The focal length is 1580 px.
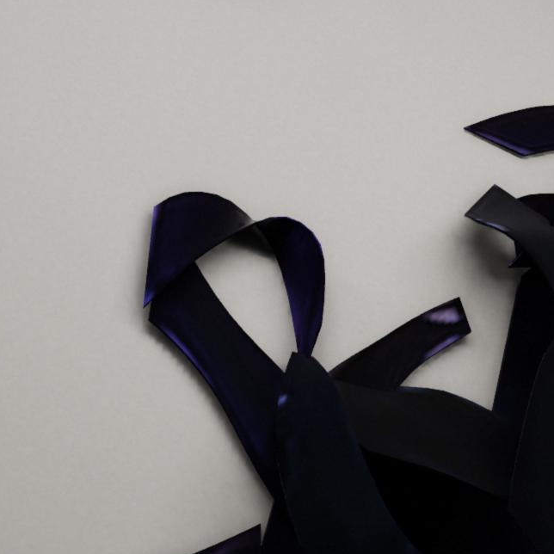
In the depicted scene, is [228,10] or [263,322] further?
[228,10]

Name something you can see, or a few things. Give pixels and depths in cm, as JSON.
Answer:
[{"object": "looped dark strap", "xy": [253, 372], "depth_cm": 83.7}]

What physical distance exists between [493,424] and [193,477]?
0.17 metres

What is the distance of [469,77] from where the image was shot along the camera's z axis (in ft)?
3.45

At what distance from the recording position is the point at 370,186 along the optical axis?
95.7 cm

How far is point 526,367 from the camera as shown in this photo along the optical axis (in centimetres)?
91.2

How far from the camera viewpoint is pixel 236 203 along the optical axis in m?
0.91

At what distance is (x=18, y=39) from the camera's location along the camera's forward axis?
3.020 feet

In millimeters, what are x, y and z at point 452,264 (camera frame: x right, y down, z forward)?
(104, -7, 944)

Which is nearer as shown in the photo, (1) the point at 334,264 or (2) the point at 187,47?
(1) the point at 334,264

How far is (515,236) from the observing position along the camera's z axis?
0.90m

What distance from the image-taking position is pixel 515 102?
1.05m

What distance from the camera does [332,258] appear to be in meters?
0.91

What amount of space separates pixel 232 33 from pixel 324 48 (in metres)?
0.06

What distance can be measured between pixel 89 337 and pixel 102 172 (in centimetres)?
11.3

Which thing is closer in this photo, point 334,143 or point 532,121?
point 334,143

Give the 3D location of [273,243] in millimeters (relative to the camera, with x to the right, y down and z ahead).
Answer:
(-2, -19, 894)

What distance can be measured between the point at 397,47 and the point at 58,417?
1.277ft
